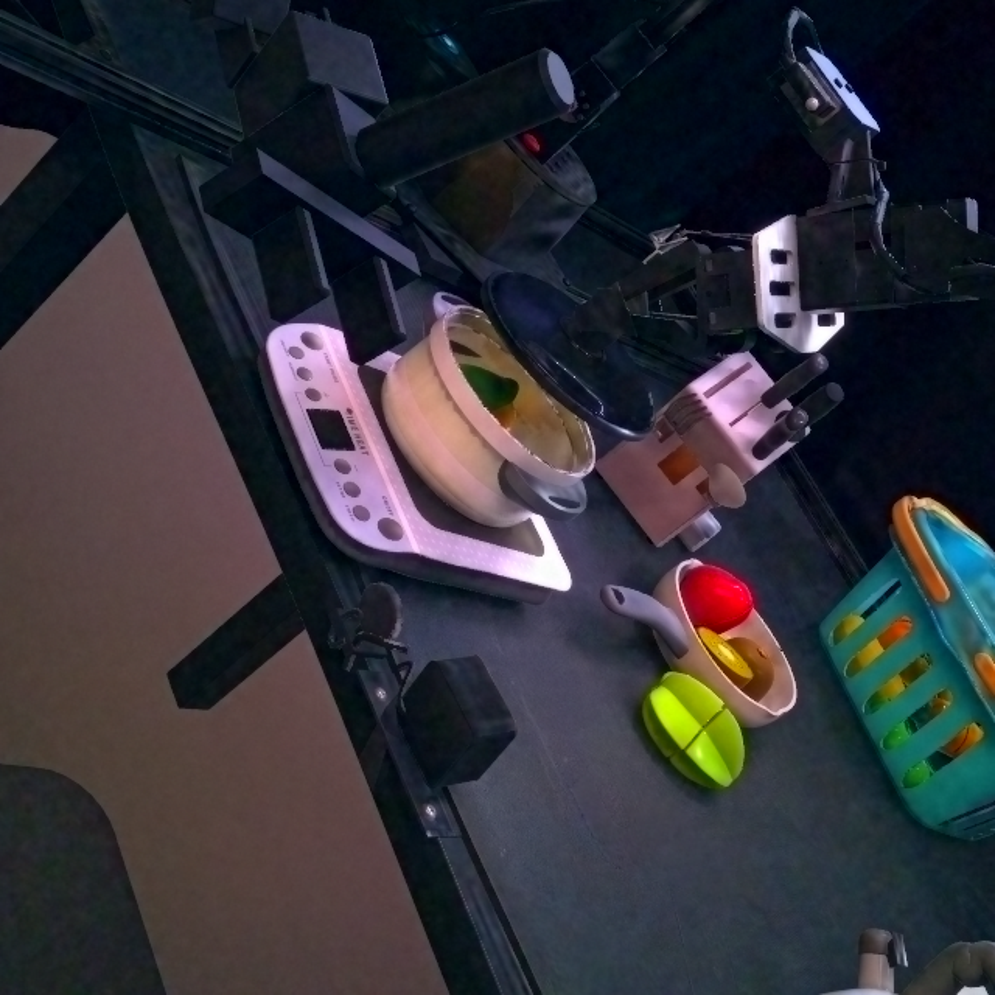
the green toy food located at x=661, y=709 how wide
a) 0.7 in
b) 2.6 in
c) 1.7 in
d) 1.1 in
c
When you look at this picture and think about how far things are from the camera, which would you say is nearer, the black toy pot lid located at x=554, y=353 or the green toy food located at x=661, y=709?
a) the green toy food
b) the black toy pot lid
b
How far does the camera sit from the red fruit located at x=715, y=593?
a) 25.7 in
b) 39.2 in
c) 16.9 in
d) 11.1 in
b
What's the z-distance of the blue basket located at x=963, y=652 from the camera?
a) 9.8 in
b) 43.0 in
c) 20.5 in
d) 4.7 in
b
